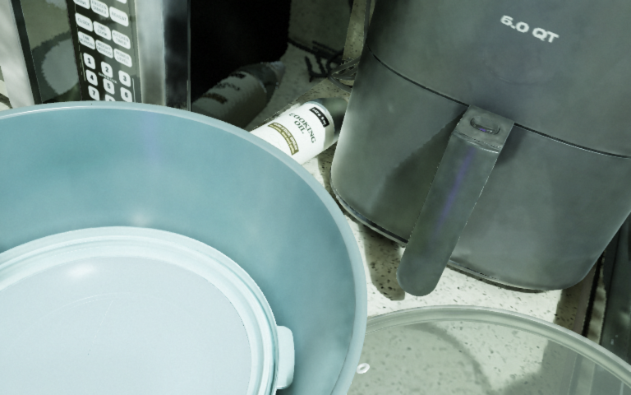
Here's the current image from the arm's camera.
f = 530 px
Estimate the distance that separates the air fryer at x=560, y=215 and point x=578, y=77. 108mm
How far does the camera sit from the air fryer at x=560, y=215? 398mm
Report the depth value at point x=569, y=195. 386mm
